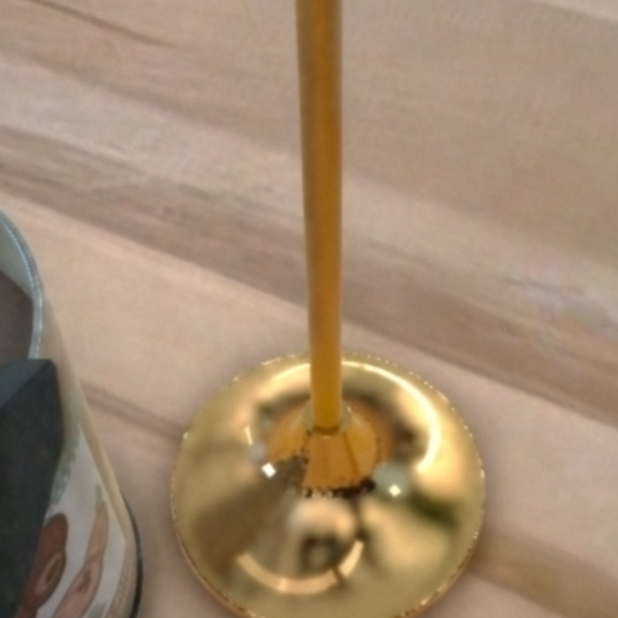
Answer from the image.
Relative to the camera, the gold candle stick holder at pixel (x=298, y=486) sits at a depth of 21 cm.
The gold candle stick holder at pixel (x=298, y=486) and the spot at pixel (x=14, y=3) are 20 cm apart.
The spot at pixel (x=334, y=540) is at a depth of 21 cm.
The spot at pixel (x=520, y=417) appears at a camera distance of 24 cm.
Looking through the camera, the spot at pixel (x=385, y=429) is about 22 cm away.
